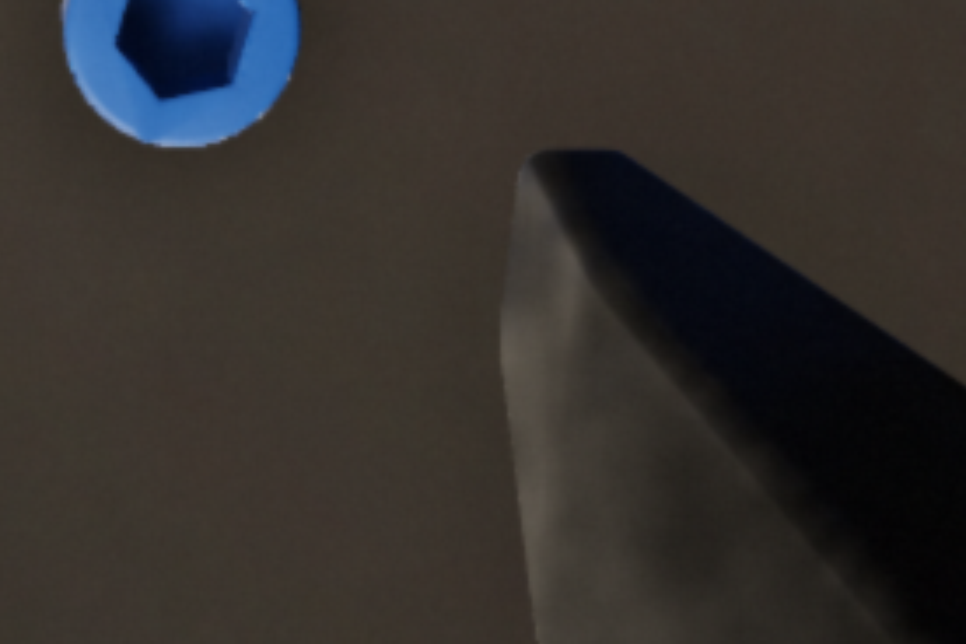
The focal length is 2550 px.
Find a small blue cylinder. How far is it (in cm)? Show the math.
Pixel: (183, 43)
Opposite edges: (63, 22), (300, 22)
Span in pixels = 300 - 63 = 237 px
True span ≈ 1.3 cm
Distance from the camera = focal length * true span / span in pixels = 2550 * 1.3 / 237 = 14.0 cm
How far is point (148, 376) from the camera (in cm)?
17.0
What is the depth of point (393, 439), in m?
0.172
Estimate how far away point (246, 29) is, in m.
0.137
